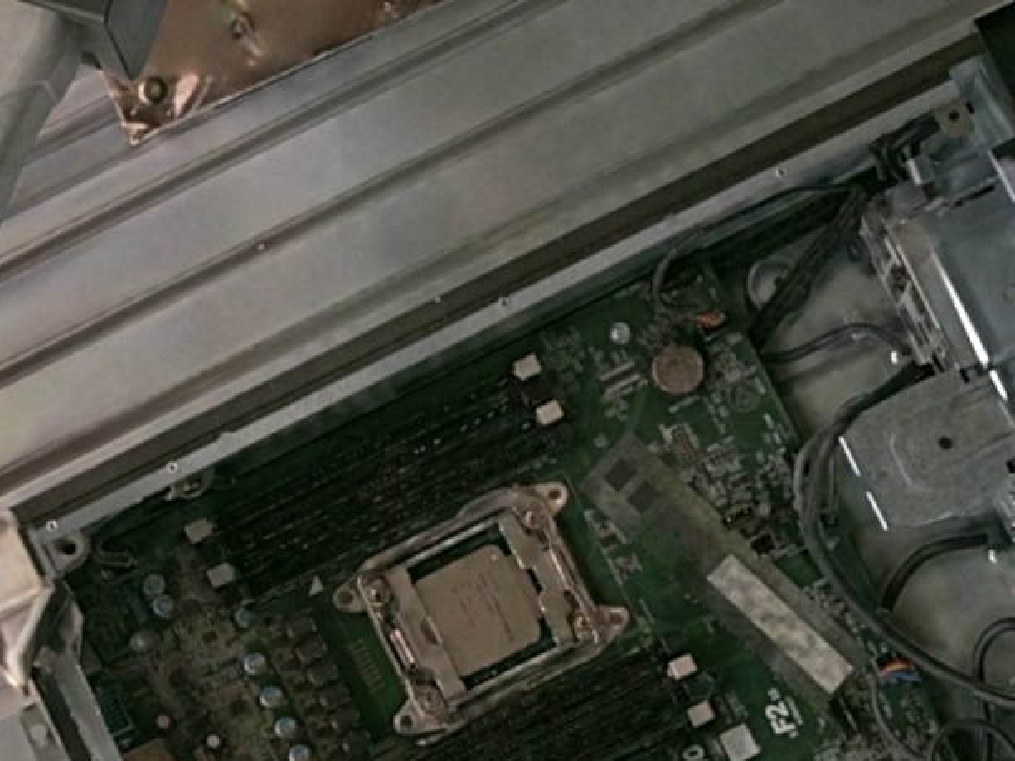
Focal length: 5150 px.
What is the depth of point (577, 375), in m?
2.068
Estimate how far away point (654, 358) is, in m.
2.060
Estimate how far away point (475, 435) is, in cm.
206.8
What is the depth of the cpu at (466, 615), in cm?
206.0
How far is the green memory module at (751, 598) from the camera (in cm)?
205.7
